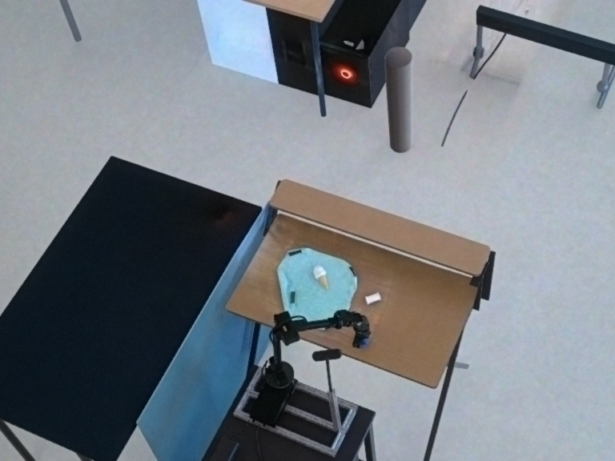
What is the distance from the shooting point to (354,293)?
12.435ft

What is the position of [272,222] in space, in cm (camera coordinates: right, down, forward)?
(-13.0, -2.8, 399.1)

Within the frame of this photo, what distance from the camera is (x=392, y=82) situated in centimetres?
460.5

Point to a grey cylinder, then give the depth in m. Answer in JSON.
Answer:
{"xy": [398, 64], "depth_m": 4.671}

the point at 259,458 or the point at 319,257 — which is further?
the point at 319,257

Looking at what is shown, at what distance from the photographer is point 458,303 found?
372.8cm

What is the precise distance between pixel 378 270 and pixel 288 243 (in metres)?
0.351

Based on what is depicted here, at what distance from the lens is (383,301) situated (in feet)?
12.340

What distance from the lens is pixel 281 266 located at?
387.6cm

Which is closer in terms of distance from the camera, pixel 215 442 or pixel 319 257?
pixel 215 442

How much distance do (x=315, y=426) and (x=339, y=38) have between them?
6.803 ft

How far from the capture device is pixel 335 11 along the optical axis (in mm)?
5064

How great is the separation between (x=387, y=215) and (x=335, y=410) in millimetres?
758

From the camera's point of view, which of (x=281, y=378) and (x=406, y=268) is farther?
(x=406, y=268)

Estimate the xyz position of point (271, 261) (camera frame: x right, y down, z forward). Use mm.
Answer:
(-133, 112, 3897)

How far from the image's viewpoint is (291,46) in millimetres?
5033

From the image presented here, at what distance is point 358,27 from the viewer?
196.89 inches

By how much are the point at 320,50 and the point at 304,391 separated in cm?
192.4
